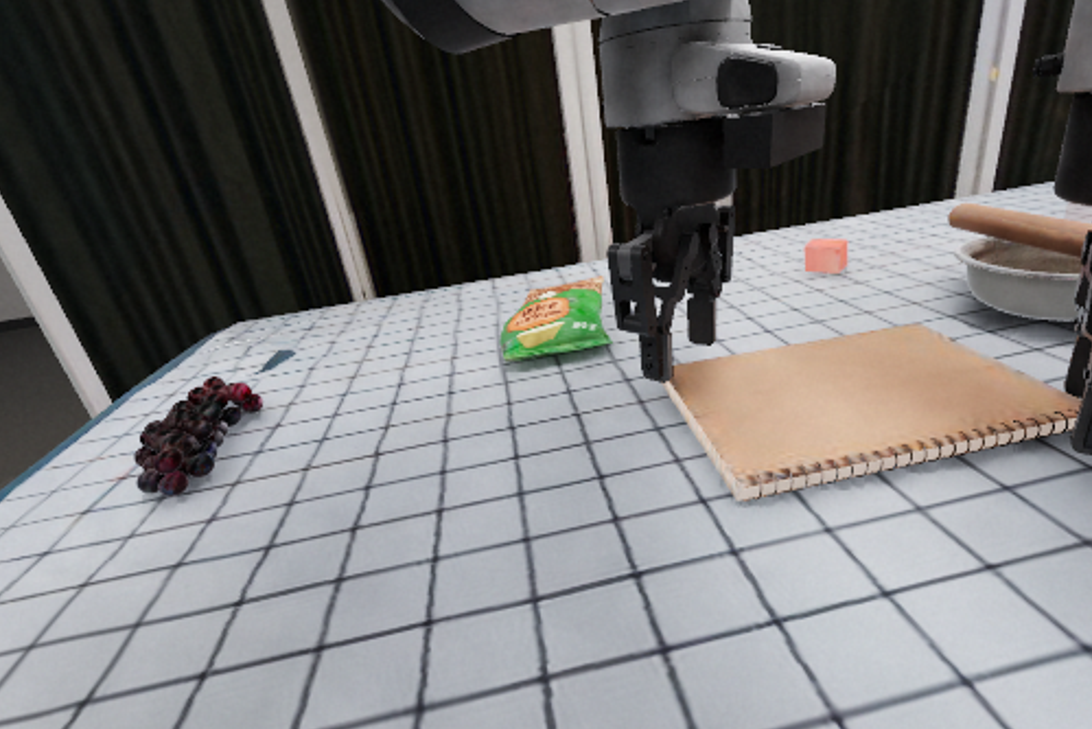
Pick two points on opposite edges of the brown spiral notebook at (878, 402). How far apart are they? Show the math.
Actual size: about 22.1 cm
Opposite edges: (694, 435), (1034, 376)
Apparent size = sqrt((1034 - 694)^2 + (435 - 376)^2) = 345 px
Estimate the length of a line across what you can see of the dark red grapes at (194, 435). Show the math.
Actual size: about 11.0 cm
Opposite edges: (135, 483), (251, 390)
Apparent size = sqrt((251 - 135)^2 + (483 - 390)^2) = 149 px
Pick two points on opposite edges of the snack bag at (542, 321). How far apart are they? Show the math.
Actual size: about 10.3 cm
Opposite edges: (501, 330), (601, 310)
Apparent size = sqrt((601 - 501)^2 + (330 - 310)^2) = 102 px
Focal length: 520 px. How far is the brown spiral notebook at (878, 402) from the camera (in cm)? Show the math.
Depth = focal length * actual size / apparent size = 520 * 22.1 / 345 = 33.3 cm
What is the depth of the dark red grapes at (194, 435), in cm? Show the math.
Depth = focal length * actual size / apparent size = 520 * 11.0 / 149 = 38.4 cm
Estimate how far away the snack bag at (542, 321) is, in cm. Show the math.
Depth = focal length * actual size / apparent size = 520 * 10.3 / 102 = 52.5 cm
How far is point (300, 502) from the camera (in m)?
0.332
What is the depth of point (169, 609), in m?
0.263
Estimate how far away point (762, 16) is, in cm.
116.1
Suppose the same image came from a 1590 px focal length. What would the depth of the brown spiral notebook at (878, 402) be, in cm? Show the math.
Depth = focal length * actual size / apparent size = 1590 * 22.1 / 345 = 101.9 cm
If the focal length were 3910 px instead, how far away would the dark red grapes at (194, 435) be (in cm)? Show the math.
Depth = focal length * actual size / apparent size = 3910 * 11.0 / 149 = 288.7 cm
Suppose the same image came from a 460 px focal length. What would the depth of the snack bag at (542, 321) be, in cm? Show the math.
Depth = focal length * actual size / apparent size = 460 * 10.3 / 102 = 46.5 cm
